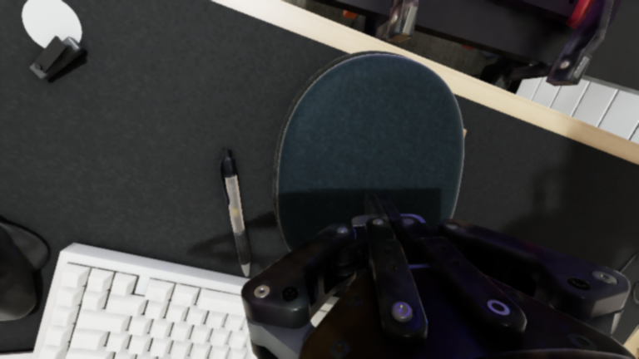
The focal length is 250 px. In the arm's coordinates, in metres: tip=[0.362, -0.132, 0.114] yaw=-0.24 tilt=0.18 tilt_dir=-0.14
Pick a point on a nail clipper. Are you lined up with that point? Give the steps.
Nail clipper: at (48, 63)
Going straight down, the gripper lands at: (360, 192)
Offset right in the image ≈ -0.224 m
Offset up in the image ≈ 0.109 m
Image right, in the arm's axes = (cos(yaw), sin(yaw)) = (cos(-0.24), sin(-0.24)) = (0.971, -0.238)
Image up, in the arm's axes = (-sin(yaw), cos(yaw)) = (0.238, 0.971)
Move = offset right × image right + offset up × image up = -0.224 × (0.971, -0.238) + 0.109 × (0.238, 0.971) = (-0.192, 0.159) m
Goal = tip + move = (0.362, -0.132) + (-0.192, 0.159) = (0.170, 0.027) m
Distance to move = √((-0.192)² + 0.159²) = 0.249 m
Lined up (within 0.02 m)? 0.249 ≥ 0.02, so no
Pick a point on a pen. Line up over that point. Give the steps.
Pen: at (243, 238)
Going straight down, the gripper lands at: (360, 192)
Offset right in the image ≈ -0.106 m
Offset up in the image ≈ -0.057 m
Image right, in the arm's axes = (cos(yaw), sin(yaw)) = (cos(-0.24), sin(-0.24)) = (0.971, -0.238)
Image up, in the arm's axes = (-sin(yaw), cos(yaw)) = (0.238, 0.971)
Move = offset right × image right + offset up × image up = -0.106 × (0.971, -0.238) + (-0.057) × (0.238, 0.971) = (-0.116, -0.030) m
Goal = tip + move = (0.362, -0.132) + (-0.116, -0.030) = (0.246, -0.162) m
Distance to move = √((-0.116)² + (-0.030)²) = 0.120 m
Lined up before moving (within 0.02 m)? 0.120 ≥ 0.02, so no
